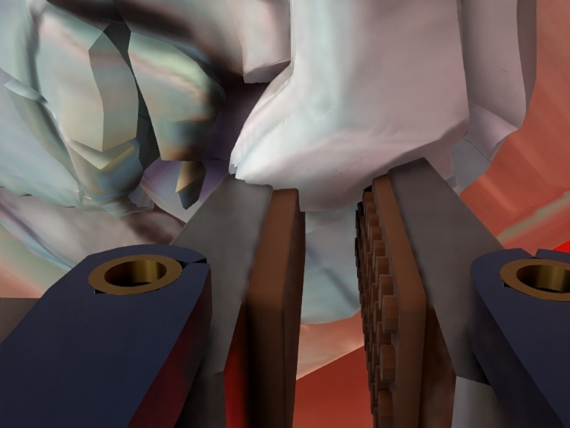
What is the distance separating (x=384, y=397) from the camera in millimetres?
55

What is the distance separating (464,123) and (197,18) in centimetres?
4.0

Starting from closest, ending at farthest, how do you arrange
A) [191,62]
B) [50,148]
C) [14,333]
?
[14,333], [191,62], [50,148]

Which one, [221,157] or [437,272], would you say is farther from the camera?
[221,157]

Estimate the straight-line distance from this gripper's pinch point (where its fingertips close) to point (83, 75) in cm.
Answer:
4.6

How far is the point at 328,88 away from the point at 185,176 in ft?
0.145

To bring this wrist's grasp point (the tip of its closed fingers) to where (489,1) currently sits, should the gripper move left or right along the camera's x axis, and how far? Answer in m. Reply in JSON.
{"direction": "right", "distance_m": 0.023}

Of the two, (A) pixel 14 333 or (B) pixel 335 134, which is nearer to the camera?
(A) pixel 14 333

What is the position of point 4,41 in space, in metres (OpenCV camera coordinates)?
(-0.059, -0.036, 0.131)

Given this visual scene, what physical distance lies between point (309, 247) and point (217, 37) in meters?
0.078

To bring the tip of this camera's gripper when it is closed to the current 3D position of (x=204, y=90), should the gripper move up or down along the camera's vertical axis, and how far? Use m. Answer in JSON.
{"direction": "up", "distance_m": 0.017}

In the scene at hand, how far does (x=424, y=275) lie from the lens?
5.1 centimetres

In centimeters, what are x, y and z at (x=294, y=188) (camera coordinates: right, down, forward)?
(0.1, -0.3, 7.5)

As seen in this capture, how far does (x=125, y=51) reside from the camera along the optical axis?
0.118 m

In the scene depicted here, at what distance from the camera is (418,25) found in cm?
8.5

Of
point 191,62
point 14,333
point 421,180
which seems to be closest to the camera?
point 14,333

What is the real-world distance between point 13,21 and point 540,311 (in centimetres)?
12.3

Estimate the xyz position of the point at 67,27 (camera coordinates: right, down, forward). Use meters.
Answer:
(-0.035, -0.030, 0.100)

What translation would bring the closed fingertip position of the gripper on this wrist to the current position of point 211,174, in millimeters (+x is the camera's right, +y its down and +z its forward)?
(-21, -6, 19)

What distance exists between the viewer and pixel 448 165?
9.8 centimetres

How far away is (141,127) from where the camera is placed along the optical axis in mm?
131

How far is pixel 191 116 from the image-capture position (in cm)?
10.1

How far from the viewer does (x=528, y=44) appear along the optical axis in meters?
0.094

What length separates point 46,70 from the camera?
0.119 meters

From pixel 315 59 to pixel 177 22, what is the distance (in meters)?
0.024

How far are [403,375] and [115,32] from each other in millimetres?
91

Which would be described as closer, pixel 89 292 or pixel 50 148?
pixel 89 292
